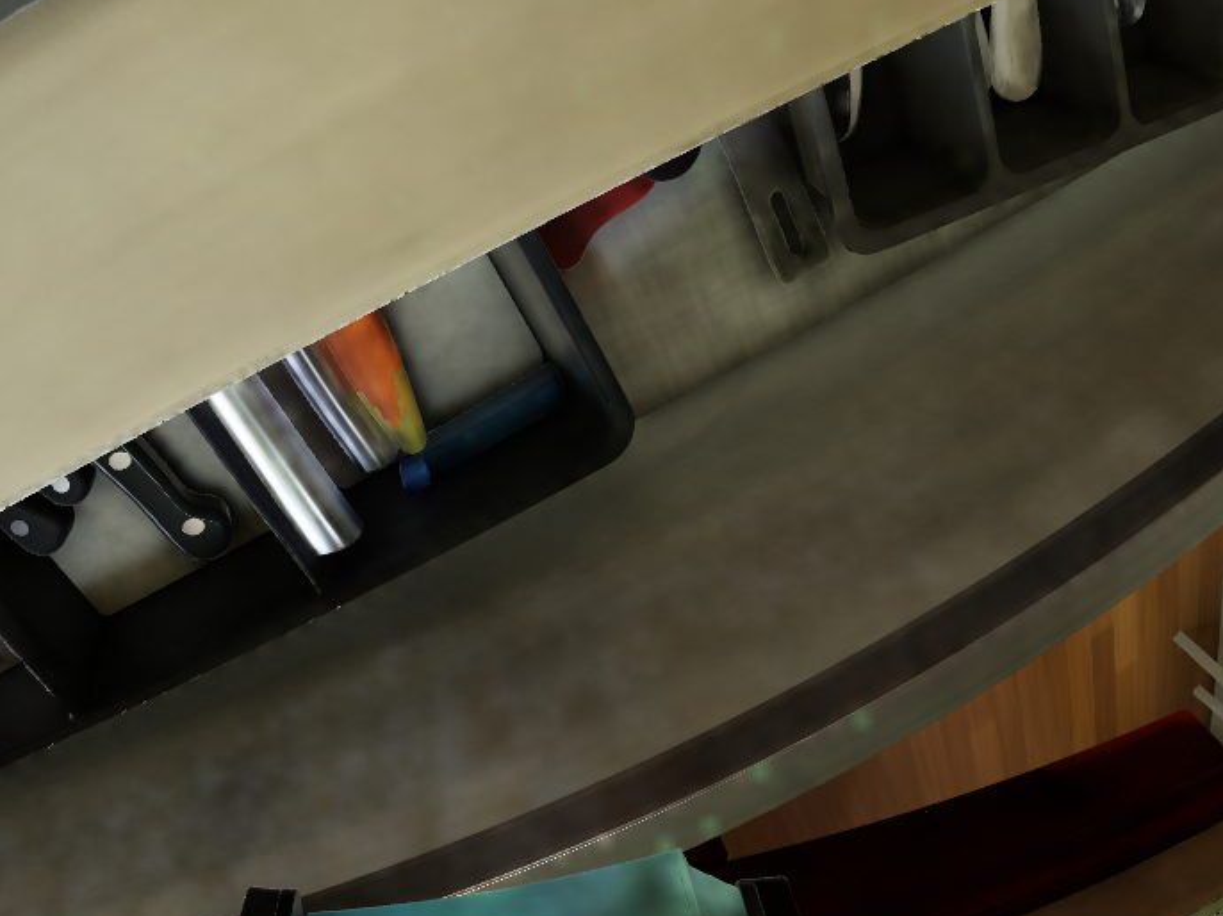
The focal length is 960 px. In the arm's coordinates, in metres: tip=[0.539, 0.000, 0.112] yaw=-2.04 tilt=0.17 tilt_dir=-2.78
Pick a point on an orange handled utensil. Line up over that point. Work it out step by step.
Orange handled utensil: at (359, 359)
Where the gripper would land: (416, 367)
Offset right in the image ≈ -0.018 m
Offset up in the image ≈ 0.010 m
Image right, in the arm's axes = (cos(yaw), sin(yaw)) = (cos(-2.04), sin(-2.04)) = (-0.452, -0.892)
Image up, in the arm's axes = (-sin(yaw), cos(yaw)) = (0.892, -0.452)
Move = offset right · image right + offset up · image up = -0.018 · (-0.452, -0.892) + 0.010 · (0.892, -0.452) = (0.017, 0.012) m
Target = tip + move = (0.539, 0.000) + (0.017, 0.012) = (0.556, 0.012) m
Distance to move = √(0.017² + 0.012²) = 0.021 m
Lined up to begin with (within 0.02 m)? 0.021 ≥ 0.02, so no
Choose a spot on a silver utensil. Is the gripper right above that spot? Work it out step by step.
Silver utensil: at (254, 419)
Where the gripper would land: (416, 367)
Offset right in the image ≈ -0.049 m
Offset up in the image ≈ 0.002 m
Image right, in the arm's axes = (cos(yaw), sin(yaw)) = (cos(-2.04), sin(-2.04)) = (-0.452, -0.892)
Image up, in the arm's axes = (-sin(yaw), cos(yaw)) = (0.892, -0.452)
Move = offset right · image right + offset up · image up = -0.049 · (-0.452, -0.892) + 0.002 · (0.892, -0.452) = (0.024, 0.043) m
Target = tip + move = (0.539, 0.000) + (0.024, 0.043) = (0.563, 0.043) m
Distance to move = √(0.024² + 0.043²) = 0.049 m
Lined up (within 0.02 m)? 0.049 ≥ 0.02, so no
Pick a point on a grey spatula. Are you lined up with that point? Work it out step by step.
Grey spatula: at (760, 164)
Where the gripper would land: (416, 367)
Offset right in the image ≈ 0.113 m
Offset up in the image ≈ 0.064 m
Image right, in the arm's axes = (cos(yaw), sin(yaw)) = (cos(-2.04), sin(-2.04)) = (-0.452, -0.892)
Image up, in the arm's axes = (-sin(yaw), cos(yaw)) = (0.892, -0.452)
Move = offset right · image right + offset up · image up = 0.113 · (-0.452, -0.892) + 0.064 · (0.892, -0.452) = (0.006, -0.130) m
Target = tip + move = (0.539, 0.000) + (0.006, -0.130) = (0.545, -0.130) m
Distance to move = √(0.006² + (-0.130)²) = 0.130 m
Lined up (within 0.02 m)? 0.130 ≥ 0.02, so no
